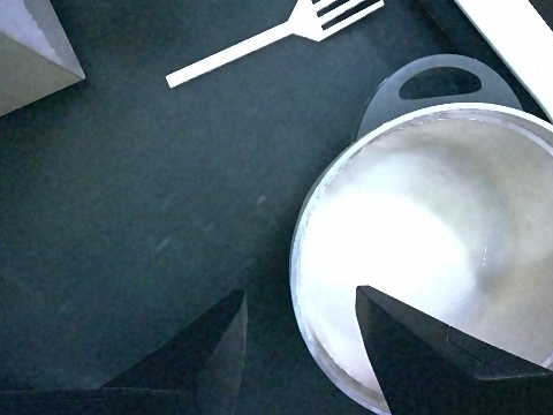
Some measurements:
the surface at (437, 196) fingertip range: 101 mm
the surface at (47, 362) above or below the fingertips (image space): below
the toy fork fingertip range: 132 mm
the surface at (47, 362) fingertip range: 158 mm
